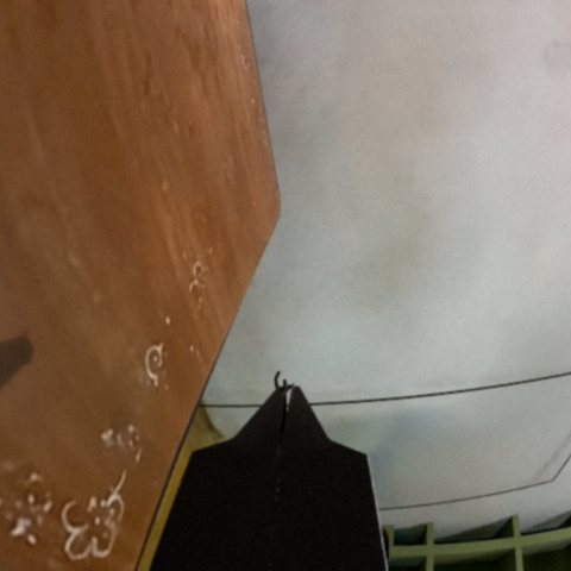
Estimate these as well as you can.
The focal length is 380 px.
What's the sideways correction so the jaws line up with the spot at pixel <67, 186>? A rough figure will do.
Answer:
left 0.08 m
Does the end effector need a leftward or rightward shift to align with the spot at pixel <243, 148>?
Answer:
left
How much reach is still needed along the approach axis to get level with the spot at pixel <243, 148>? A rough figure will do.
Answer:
0.25 m
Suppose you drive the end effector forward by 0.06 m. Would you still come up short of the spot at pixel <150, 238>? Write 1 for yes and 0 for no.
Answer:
1
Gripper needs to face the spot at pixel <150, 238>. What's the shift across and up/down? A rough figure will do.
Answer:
left 0.07 m, up 0.02 m
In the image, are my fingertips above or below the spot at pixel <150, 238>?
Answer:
below
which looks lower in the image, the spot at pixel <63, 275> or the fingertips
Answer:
the fingertips
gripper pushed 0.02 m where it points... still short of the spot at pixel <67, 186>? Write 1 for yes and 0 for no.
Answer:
1
